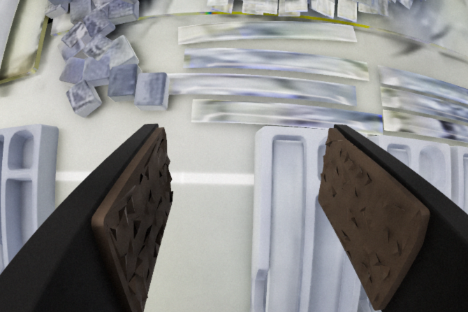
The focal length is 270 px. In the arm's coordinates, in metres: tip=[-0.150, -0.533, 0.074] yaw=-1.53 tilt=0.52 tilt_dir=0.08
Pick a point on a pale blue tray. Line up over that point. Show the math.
Pale blue tray: at (332, 302)
Spot straight below the gripper: (236, 184)
Gap right in the image ~ 0.089 m
Gap up in the image ~ -0.114 m
Image right, in the arm's axes = (cos(yaw), sin(yaw)) = (cos(-1.53), sin(-1.53)) = (0.041, -0.999)
Image up, in the arm's axes = (-sin(yaw), cos(yaw)) = (0.999, 0.041)
Move = gap right * image right + gap up * image up = 0.089 * (0.041, -0.999) + (-0.114) * (0.999, 0.041) = (-0.110, -0.094) m
Goal = tip + move = (-0.150, -0.533) + (-0.110, -0.094) = (-0.260, -0.627) m
Distance to move = sqrt((-0.110)**2 + (-0.094)**2) = 0.145 m
Already lined up (within 0.02 m)? 0.145 >= 0.02, so no
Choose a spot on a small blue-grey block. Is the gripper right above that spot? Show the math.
Small blue-grey block: at (77, 50)
Spot straight below the gripper: (236, 184)
Gap right in the image ~ -0.159 m
Gap up in the image ~ 0.137 m
Image right, in the arm's axes = (cos(yaw), sin(yaw)) = (cos(-1.53), sin(-1.53)) = (0.041, -0.999)
Image up, in the arm's axes = (-sin(yaw), cos(yaw)) = (0.999, 0.041)
Move = gap right * image right + gap up * image up = -0.159 * (0.041, -0.999) + 0.137 * (0.999, 0.041) = (0.130, 0.164) m
Goal = tip + move = (-0.150, -0.533) + (0.130, 0.164) = (-0.020, -0.369) m
Distance to move = sqrt(0.130**2 + 0.164**2) = 0.209 m
Lined up (within 0.02 m)? 0.209 >= 0.02, so no
